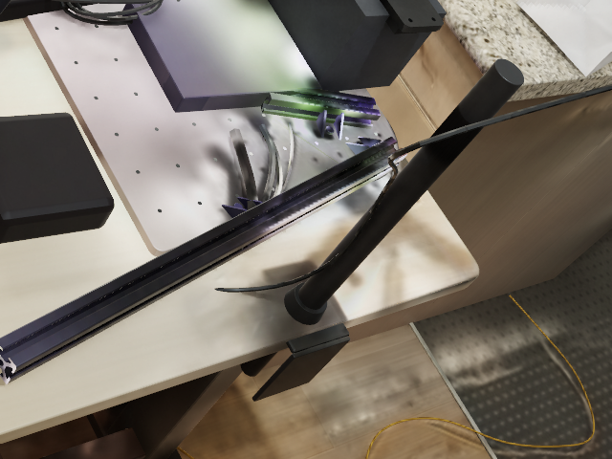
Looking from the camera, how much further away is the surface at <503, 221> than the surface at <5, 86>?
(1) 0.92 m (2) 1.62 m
(1)
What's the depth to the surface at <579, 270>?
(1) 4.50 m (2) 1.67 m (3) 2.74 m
(3)
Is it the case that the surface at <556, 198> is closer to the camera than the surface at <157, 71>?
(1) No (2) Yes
(1)
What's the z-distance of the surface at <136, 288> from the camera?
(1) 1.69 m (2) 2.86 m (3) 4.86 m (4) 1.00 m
(4)
